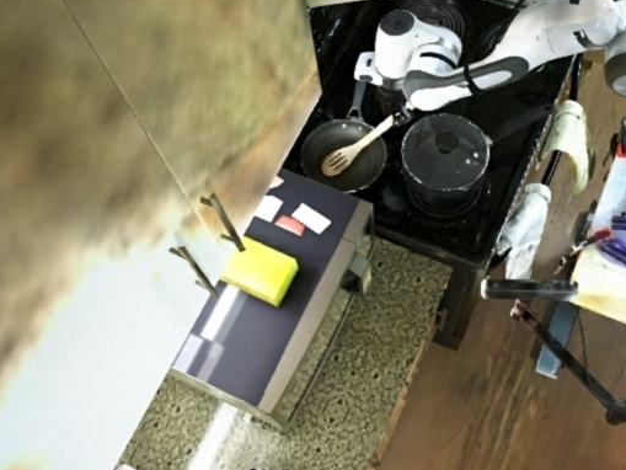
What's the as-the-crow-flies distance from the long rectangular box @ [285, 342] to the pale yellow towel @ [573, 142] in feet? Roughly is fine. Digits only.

3

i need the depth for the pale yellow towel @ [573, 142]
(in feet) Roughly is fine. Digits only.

6

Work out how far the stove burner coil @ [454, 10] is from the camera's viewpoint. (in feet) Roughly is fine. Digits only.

6

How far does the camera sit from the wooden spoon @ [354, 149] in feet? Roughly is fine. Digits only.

6

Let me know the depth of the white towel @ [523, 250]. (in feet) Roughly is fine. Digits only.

6

